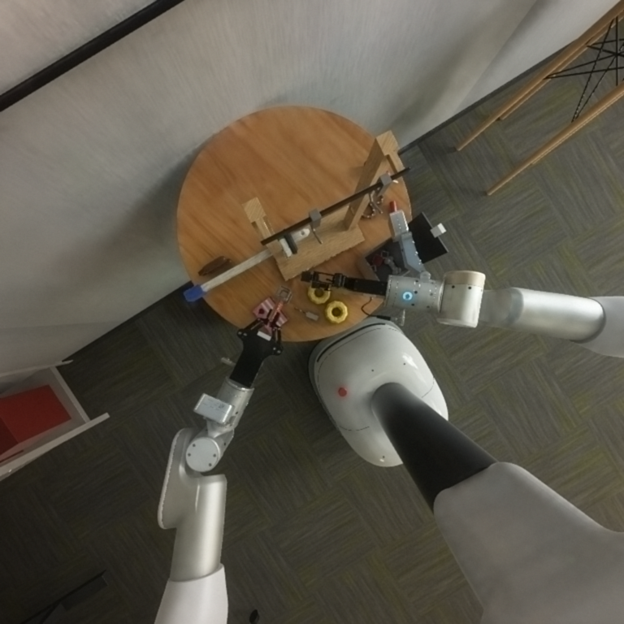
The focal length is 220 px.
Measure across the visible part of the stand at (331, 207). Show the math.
Real size ≈ 21.2 cm
Opposite edges: (261, 243), (410, 169)
Size in pixels = √((410 - 261)² + (243 - 169)²) = 166 px
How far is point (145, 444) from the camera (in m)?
1.33
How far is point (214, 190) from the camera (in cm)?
55.5
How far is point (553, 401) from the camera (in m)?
1.36
